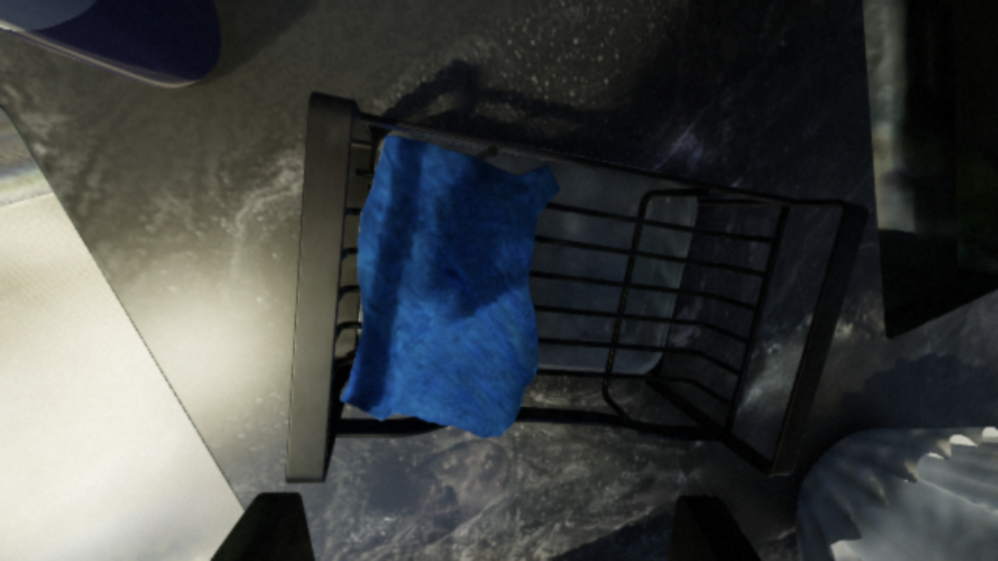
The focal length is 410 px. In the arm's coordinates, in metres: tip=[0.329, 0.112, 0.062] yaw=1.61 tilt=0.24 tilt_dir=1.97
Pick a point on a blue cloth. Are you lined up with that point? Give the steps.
Blue cloth: pixel (449, 290)
Spot straight below the gripper: (452, 364)
Gap right in the picture: about 0.000 m
Gap up in the picture: about 0.027 m
Picture right, in the arm's axes = (cos(yaw), sin(yaw)) = (cos(1.61), sin(1.61)) = (-0.039, 0.999)
Picture up, in the arm's axes = (-sin(yaw), cos(yaw)) = (-0.999, -0.039)
Move = gap right * picture right + gap up * picture up = 0.000 * (-0.039, 0.999) + 0.027 * (-0.999, -0.039) = (-0.027, -0.001) m
Target = tip + move = (0.329, 0.112) + (-0.027, -0.001) = (0.302, 0.111) m
Distance to move = sqrt((-0.027)^2 + (-0.001)^2) = 0.027 m
Lined up (within 0.02 m)? 0.027 >= 0.02, so no
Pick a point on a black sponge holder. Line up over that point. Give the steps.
Black sponge holder: pixel (328, 148)
Spot straight below the gripper: (452, 364)
Gap right in the picture: about -0.033 m
Gap up in the picture: about 0.072 m
Picture right, in the arm's axes = (cos(yaw), sin(yaw)) = (cos(1.61), sin(1.61)) = (-0.039, 0.999)
Picture up, in the arm's axes = (-sin(yaw), cos(yaw)) = (-0.999, -0.039)
Move = gap right * picture right + gap up * picture up = -0.033 * (-0.039, 0.999) + 0.072 * (-0.999, -0.039) = (-0.071, -0.036) m
Target = tip + move = (0.329, 0.112) + (-0.071, -0.036) = (0.258, 0.076) m
Distance to move = sqrt((-0.071)^2 + (-0.036)^2) = 0.080 m
Lined up already (within 0.02 m)? 0.080 >= 0.02, so no
